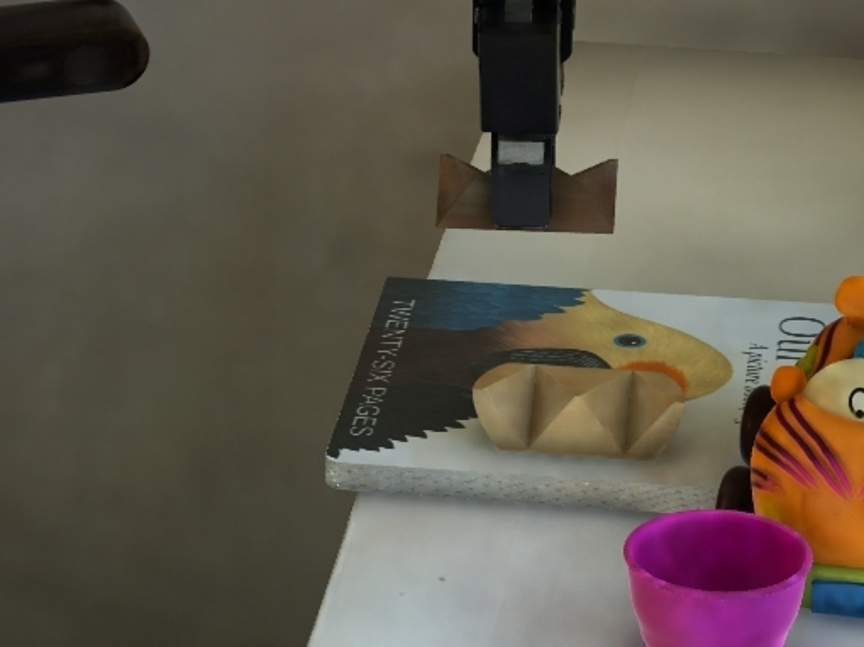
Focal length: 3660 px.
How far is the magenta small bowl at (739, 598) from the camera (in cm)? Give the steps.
Actual size ≈ 5.6 cm
Edges: (628, 578), (804, 578)
Apparent size = 804 - 628 = 176 px
Distance = focal length · actual size / apparent size = 3660 · 5.6 / 176 = 116.5 cm
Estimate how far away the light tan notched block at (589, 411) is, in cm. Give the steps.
Actual size ≈ 7.3 cm
Edges: (474, 405), (680, 417)
Apparent size = √((680 - 474)² + (417 - 405)²) = 206 px
Distance = focal length · actual size / apparent size = 3660 · 7.3 / 206 = 129.7 cm
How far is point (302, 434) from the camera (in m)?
1.82
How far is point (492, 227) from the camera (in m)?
1.31
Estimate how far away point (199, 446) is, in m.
1.83
